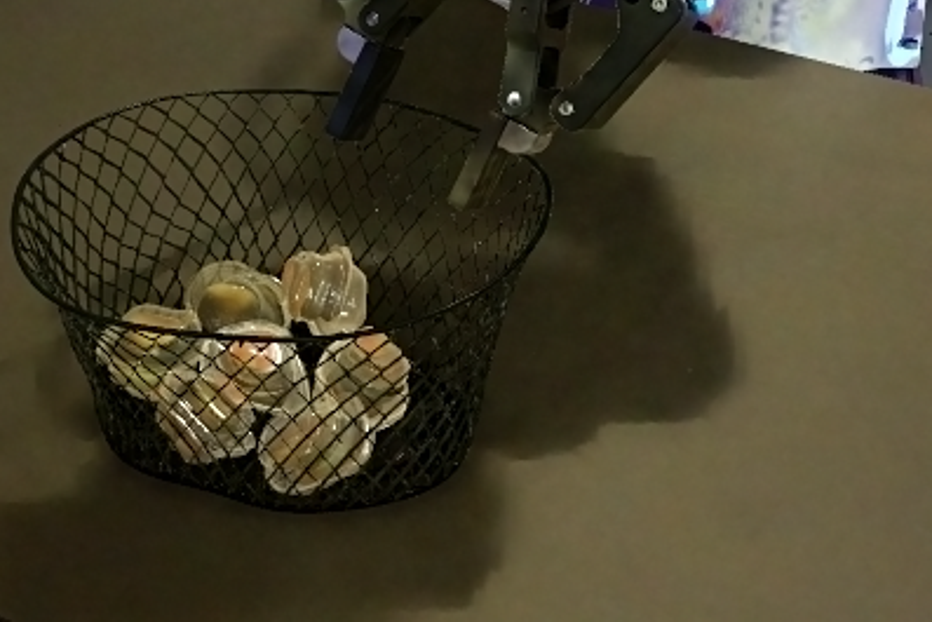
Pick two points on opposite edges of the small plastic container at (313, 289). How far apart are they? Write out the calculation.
Physical size: about 3.6 cm
Endpoints: (281, 289), (368, 289)
Size in the image = 368 - 281 = 87 px
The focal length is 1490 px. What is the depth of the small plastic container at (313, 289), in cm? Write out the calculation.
Distance from the camera = focal length * physical size / size in the image = 1490 * 3.6 / 87 = 61.7 cm
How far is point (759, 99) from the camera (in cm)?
94.2
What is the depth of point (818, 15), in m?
1.12
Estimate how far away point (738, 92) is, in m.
0.95
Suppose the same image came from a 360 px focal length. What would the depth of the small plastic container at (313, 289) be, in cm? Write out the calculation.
Distance from the camera = focal length * physical size / size in the image = 360 * 3.6 / 87 = 14.9 cm
